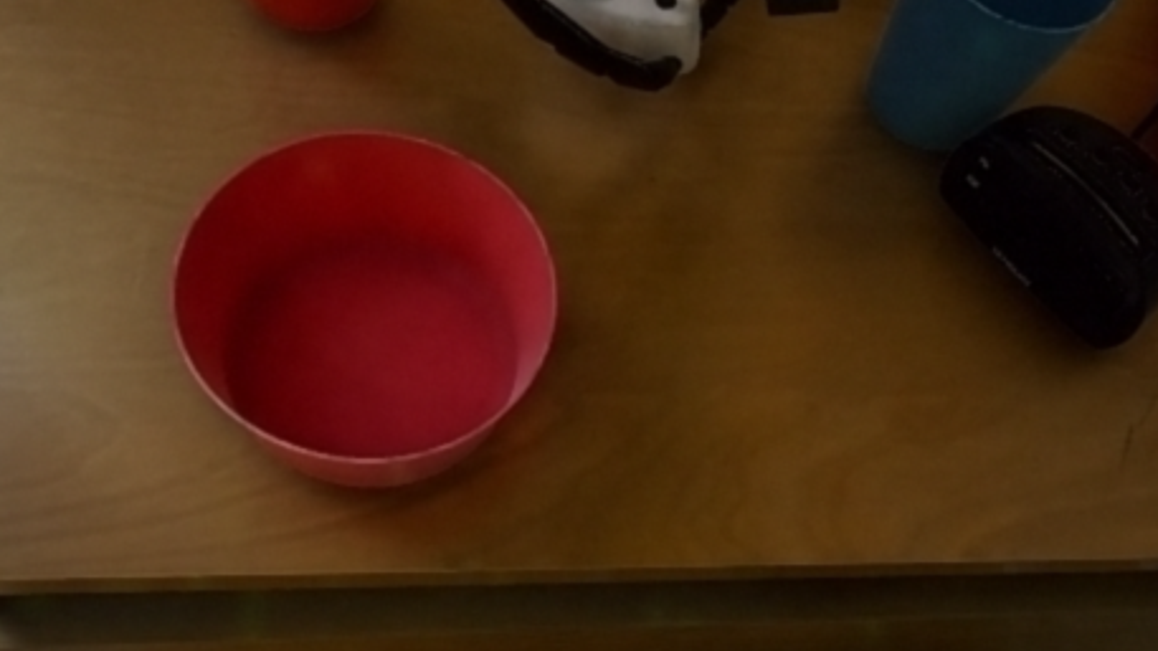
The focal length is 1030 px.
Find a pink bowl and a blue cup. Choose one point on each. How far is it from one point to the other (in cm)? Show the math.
Pink bowl: at (401, 333), depth ≈ 37.1 cm
Blue cup: at (954, 13), depth ≈ 37.1 cm
Offset in the image plane ≈ 23.0 cm
Depth offset = 37.1 - 37.1 = 0.0 cm
Distance = √(offset in the image plane² + depth offset²) = √(23.0² + 0.0²) = 23.0 cm
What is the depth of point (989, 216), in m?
0.414
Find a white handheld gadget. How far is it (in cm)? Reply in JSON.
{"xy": [649, 6], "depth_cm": 39.1}
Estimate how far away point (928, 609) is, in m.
0.414
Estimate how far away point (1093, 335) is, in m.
0.409
